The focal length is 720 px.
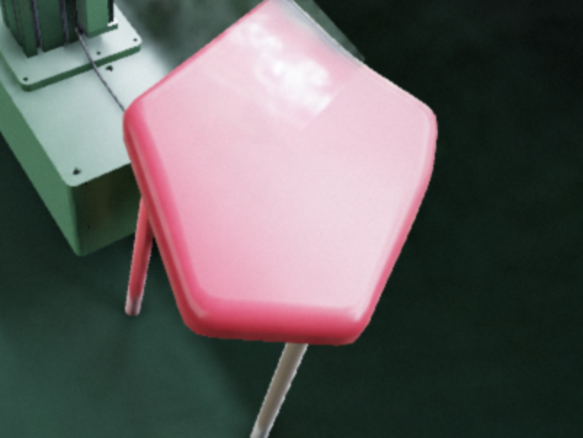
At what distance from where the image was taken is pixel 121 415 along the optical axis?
1.015 metres

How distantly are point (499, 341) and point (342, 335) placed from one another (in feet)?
2.151

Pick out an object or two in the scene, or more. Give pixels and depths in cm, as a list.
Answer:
- pink stool [307,150]: 71.8 cm

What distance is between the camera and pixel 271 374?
109.4 centimetres

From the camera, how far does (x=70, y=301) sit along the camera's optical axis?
1093 millimetres

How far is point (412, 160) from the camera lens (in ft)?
2.409

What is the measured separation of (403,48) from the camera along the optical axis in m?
1.536

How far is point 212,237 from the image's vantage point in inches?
25.30

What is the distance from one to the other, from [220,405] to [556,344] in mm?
577

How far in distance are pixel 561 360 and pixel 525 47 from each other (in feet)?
2.387

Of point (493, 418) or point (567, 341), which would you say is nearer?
point (493, 418)

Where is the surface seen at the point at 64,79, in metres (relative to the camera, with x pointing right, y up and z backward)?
(-0.324, 0.199, -1.018)

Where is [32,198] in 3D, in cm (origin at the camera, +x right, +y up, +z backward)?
(-43.1, 3.4, -117.7)

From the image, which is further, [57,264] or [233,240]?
[57,264]

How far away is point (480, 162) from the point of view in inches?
55.42

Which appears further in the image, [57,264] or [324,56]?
[57,264]

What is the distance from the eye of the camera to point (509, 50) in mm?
1595

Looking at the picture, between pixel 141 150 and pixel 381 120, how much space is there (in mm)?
251
